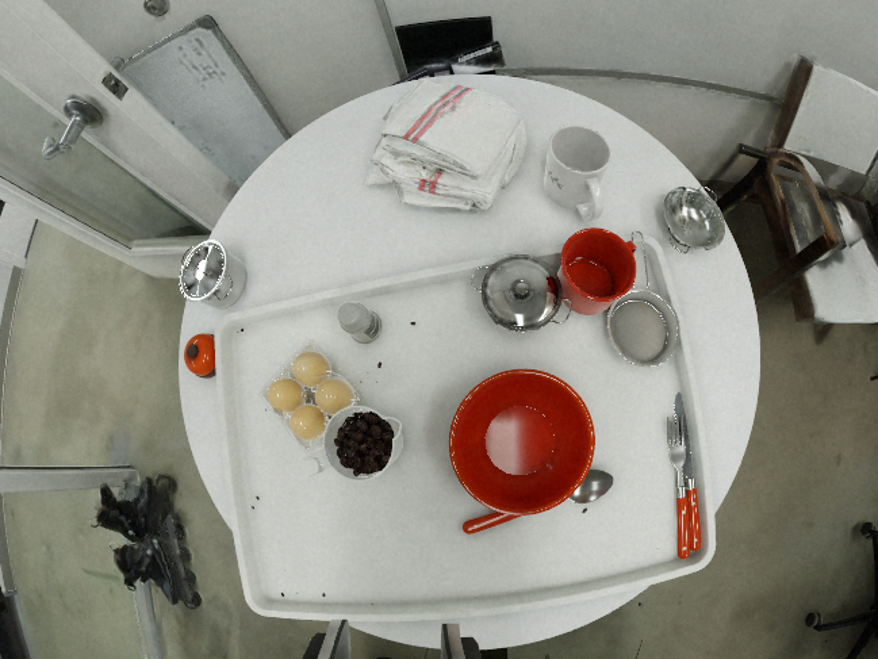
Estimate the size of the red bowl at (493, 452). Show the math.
Physical span ≈ 16.2 cm
Edge pixels: (522, 369), (522, 515)
Span in pixels = 515 - 369 = 146 px
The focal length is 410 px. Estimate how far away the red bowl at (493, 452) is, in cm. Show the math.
Depth = focal length * physical span / span in pixels = 410 * 16.2 / 146 = 45.5 cm
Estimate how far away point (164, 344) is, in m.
1.475
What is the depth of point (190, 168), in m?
0.659
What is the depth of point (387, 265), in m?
0.558
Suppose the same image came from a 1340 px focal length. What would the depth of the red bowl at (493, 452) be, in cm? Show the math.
Depth = focal length * physical span / span in pixels = 1340 * 16.2 / 146 = 148.7 cm
